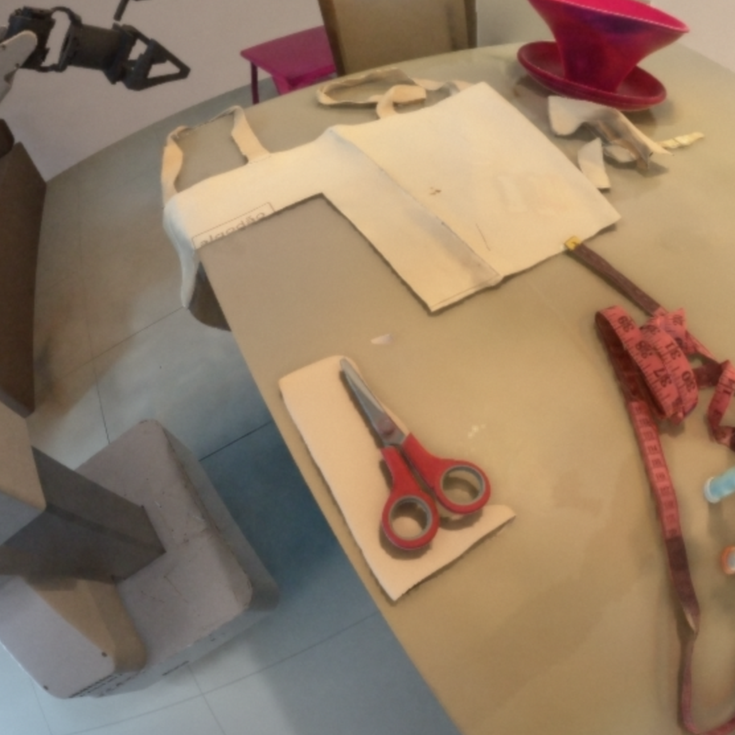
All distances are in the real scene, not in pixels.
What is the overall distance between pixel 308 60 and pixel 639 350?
1.704 meters

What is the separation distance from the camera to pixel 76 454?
1.162m

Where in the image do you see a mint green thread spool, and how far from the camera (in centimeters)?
[721, 487], 21.1 centimeters

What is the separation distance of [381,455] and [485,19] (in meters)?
1.026

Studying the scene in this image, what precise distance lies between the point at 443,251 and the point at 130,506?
0.758 metres

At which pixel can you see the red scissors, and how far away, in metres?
[411, 492], 0.238 metres

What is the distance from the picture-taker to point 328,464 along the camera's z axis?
0.262m

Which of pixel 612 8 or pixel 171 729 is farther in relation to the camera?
pixel 171 729

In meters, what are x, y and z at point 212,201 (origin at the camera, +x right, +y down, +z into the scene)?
(-0.169, -0.179, 0.427)

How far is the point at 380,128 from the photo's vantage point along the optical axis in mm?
474

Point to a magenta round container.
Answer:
[606,61]

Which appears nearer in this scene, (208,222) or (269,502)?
(208,222)

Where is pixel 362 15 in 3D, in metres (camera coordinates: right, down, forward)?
(-0.007, -0.673, 0.641)

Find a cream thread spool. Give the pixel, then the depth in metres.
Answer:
[734, 558], 0.190 metres

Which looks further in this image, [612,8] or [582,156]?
[612,8]

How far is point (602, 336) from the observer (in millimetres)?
295

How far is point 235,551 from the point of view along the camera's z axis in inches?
30.71

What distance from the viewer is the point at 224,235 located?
393mm

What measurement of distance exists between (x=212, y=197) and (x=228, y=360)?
36.27 inches

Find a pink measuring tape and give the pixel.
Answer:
(678,394)

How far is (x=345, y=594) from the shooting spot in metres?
0.929

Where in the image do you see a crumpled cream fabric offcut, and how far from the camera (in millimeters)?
[632,140], 402 millimeters

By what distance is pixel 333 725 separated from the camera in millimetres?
759
